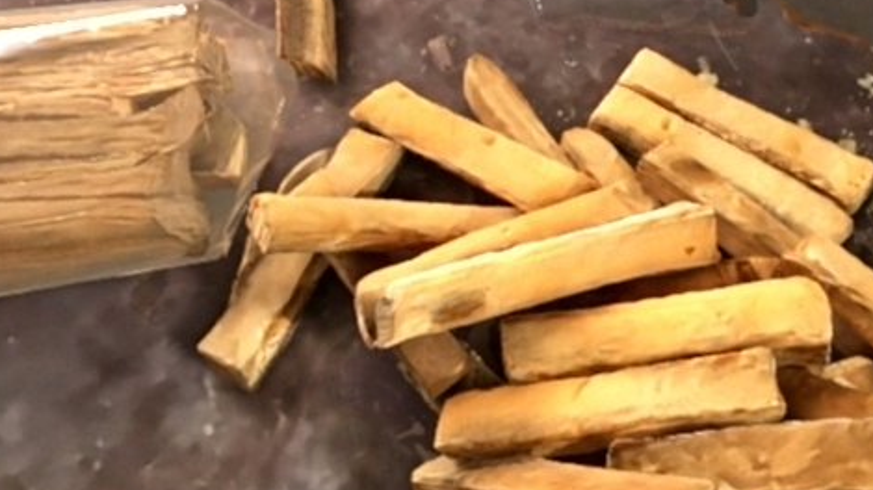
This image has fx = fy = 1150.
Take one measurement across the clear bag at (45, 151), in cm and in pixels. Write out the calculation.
Real size ≈ 18.0 cm
Edge pixels: (33, 7), (57, 285)
Size in pixels = √((57 − 33)² + (285 − 7)²) = 279 px
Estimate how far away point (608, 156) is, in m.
0.748
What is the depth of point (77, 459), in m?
0.651
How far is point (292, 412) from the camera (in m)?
0.672
